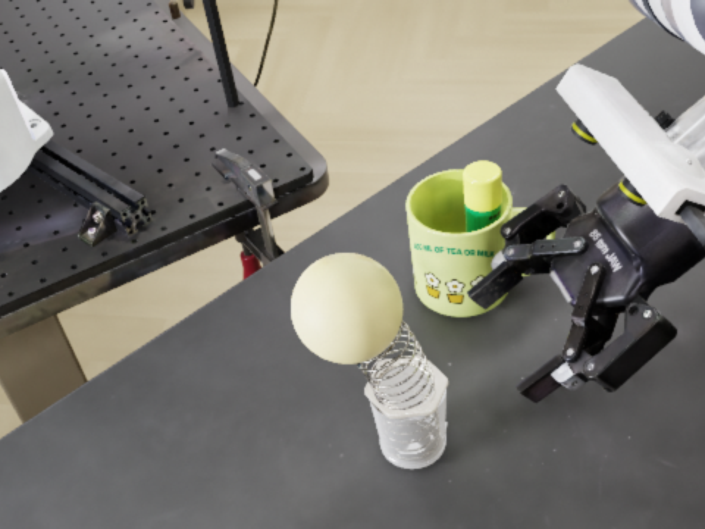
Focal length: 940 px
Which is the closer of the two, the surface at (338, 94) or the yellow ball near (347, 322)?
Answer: yellow ball near (347, 322)
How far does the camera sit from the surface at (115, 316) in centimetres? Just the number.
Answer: 191.4
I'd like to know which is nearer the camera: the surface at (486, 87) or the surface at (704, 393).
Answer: surface at (704, 393)
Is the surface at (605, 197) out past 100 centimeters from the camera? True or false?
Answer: false
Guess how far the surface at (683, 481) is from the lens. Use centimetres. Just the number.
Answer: 67.0
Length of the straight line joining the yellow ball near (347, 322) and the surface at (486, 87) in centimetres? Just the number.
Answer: 186.5
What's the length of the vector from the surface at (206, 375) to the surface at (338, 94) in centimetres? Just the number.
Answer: 170.7
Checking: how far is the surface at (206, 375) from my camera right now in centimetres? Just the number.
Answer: 79.2
